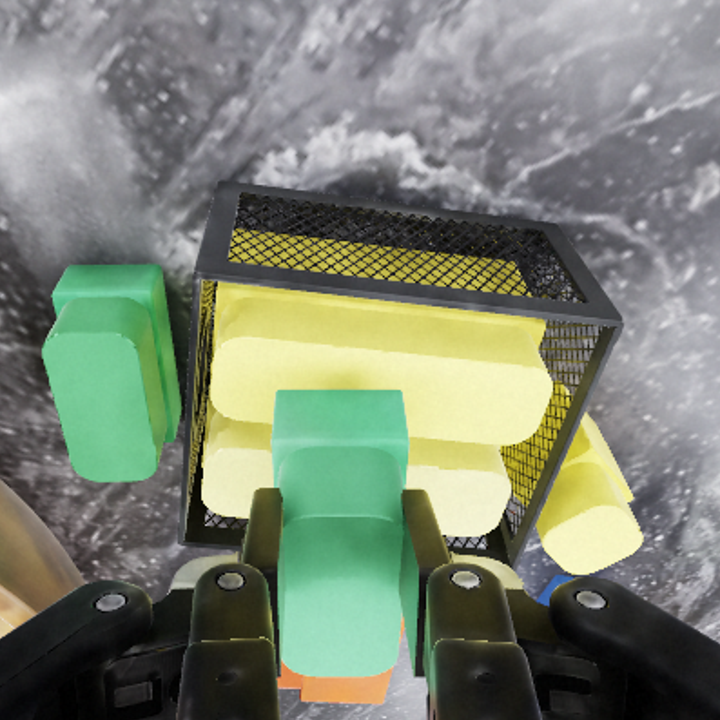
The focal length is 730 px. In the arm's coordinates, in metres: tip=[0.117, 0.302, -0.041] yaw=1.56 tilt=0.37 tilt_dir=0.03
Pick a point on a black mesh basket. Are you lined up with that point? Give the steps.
Black mesh basket: at (590, 294)
Where the gripper would land: (334, 412)
Error right in the picture ≈ 0.069 m
Error up in the picture ≈ 0.029 m
Picture right, in the arm's axes = (cos(yaw), sin(yaw)) = (cos(1.56), sin(1.56)) = (0.011, 1.000)
Picture up, in the arm's axes = (-sin(yaw), cos(yaw)) = (-1.000, 0.011)
Move = error right * picture right + error up * picture up = 0.069 * (0.011, 1.000) + 0.029 * (-1.000, 0.011) = (-0.028, 0.069) m
New position = tip + move = (0.117, 0.302) + (-0.028, 0.069) = (0.089, 0.371) m
Distance to move = sqrt((-0.028)^2 + 0.069^2) = 0.074 m
Lined up (within 0.02 m)? 0.074 >= 0.02, so no
